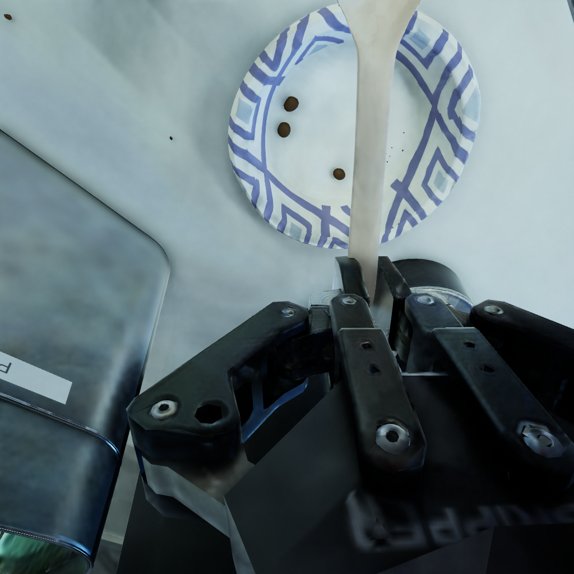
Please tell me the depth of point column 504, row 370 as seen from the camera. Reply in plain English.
Around 3.4 in.
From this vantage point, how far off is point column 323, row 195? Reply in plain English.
Roughly 11.9 in.
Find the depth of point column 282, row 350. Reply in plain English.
4.7 in or so.
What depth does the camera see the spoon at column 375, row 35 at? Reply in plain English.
Looks like 5.1 in.
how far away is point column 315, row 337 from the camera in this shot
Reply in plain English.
4.7 in.
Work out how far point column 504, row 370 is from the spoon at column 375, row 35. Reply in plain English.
roughly 4.3 in
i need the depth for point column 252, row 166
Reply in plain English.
It's roughly 10.1 in from the lens.
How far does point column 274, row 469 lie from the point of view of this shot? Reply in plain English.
Estimated at 2.9 in.
